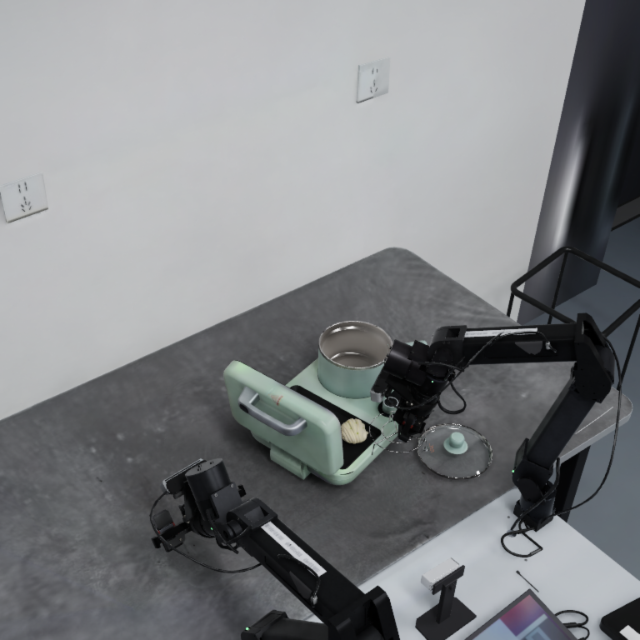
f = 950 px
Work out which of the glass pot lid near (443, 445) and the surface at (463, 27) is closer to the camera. the glass pot lid near (443, 445)
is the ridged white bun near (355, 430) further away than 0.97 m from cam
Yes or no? yes
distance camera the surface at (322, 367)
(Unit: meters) 2.00 m
